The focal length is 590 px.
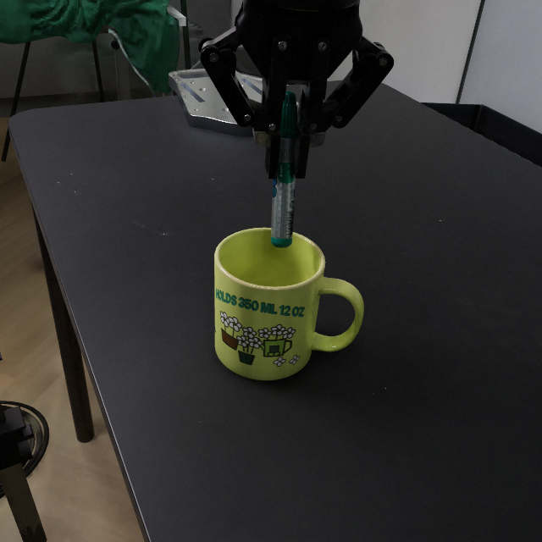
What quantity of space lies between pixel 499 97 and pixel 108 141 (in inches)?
41.22

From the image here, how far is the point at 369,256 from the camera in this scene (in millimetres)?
649

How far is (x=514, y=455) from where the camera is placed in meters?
0.44

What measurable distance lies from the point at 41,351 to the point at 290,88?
3.135 ft

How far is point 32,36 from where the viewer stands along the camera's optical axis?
1.45 metres

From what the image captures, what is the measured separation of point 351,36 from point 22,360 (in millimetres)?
1384

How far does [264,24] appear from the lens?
1.234 ft

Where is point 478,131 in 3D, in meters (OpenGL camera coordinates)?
(0.532, 0.356, -1.515)

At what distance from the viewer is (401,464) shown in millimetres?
426

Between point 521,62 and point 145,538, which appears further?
point 521,62

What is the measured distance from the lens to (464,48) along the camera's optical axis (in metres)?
1.56

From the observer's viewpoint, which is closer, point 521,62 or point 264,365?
point 264,365

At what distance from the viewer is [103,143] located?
2.780 ft

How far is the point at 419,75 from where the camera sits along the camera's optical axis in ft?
5.71

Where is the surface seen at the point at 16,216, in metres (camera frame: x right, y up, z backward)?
(-0.902, 0.194, -2.100)

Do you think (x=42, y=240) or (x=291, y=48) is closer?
(x=291, y=48)

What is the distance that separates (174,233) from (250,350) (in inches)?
9.51
